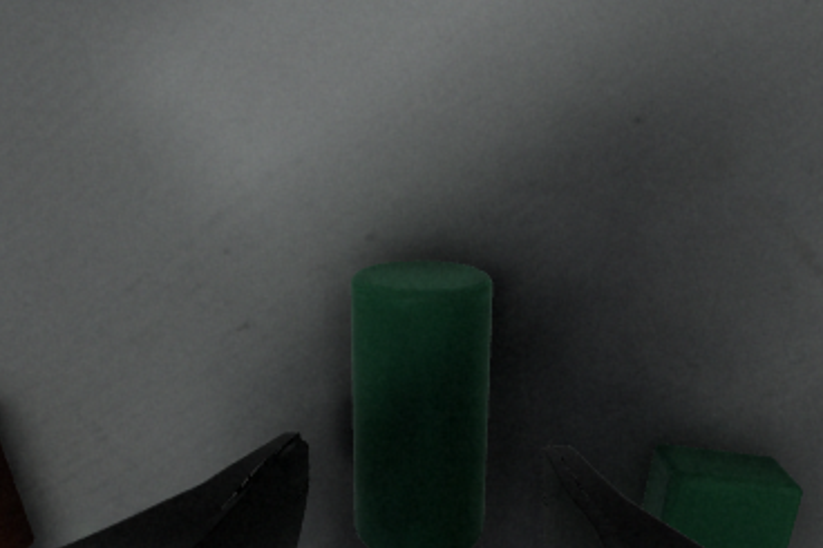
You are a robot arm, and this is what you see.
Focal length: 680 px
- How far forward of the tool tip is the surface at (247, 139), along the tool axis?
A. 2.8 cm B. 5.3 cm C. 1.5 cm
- B. 5.3 cm
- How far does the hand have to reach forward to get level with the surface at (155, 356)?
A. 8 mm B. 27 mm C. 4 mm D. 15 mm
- B. 27 mm
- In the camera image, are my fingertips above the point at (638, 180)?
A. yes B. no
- B. no
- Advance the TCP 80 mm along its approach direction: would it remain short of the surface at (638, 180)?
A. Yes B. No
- B. No
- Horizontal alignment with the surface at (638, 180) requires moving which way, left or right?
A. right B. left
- A. right
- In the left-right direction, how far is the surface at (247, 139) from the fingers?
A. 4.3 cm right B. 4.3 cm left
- B. 4.3 cm left
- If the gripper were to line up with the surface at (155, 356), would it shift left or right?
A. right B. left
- B. left
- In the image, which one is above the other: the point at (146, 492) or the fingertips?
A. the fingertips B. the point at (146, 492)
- A. the fingertips
